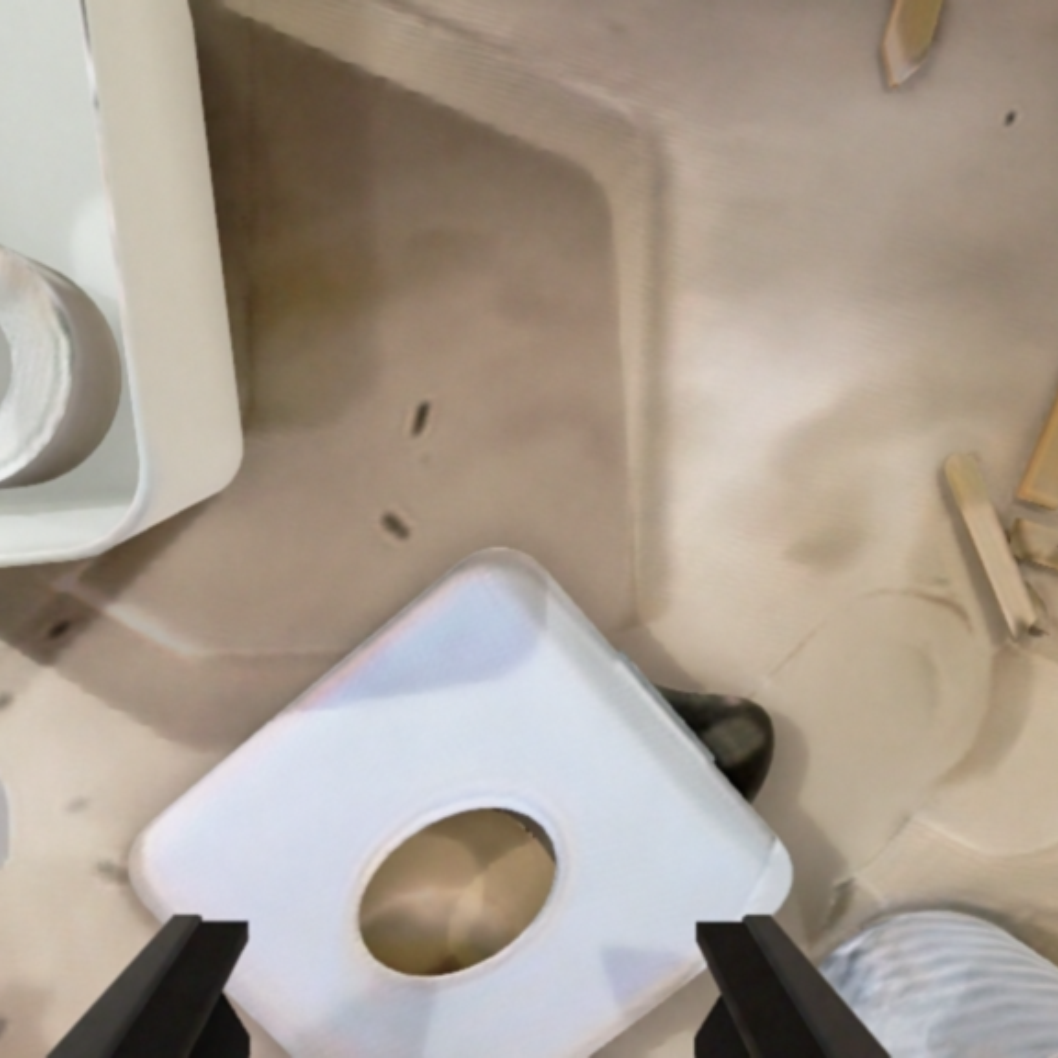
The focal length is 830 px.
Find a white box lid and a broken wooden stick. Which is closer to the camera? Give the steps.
White box lid: pixel (562, 713), depth ~ 19.4 cm
Broken wooden stick: pixel (967, 476), depth ~ 21.6 cm
Compare the depths: 19.4 < 21.6
Answer: white box lid
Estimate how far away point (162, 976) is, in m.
0.11
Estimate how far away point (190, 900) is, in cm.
20.6
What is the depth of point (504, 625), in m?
0.19
